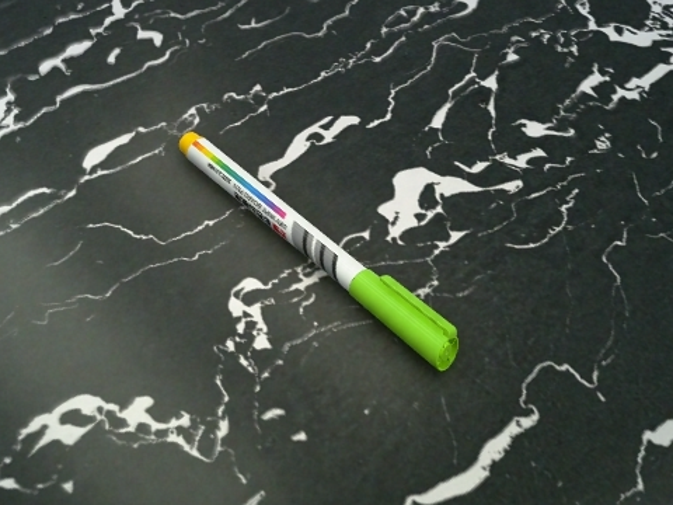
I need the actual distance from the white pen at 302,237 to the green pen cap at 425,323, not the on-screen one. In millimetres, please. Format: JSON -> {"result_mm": 56}
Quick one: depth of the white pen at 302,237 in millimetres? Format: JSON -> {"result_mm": 299}
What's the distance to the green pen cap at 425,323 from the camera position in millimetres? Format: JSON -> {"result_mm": 271}
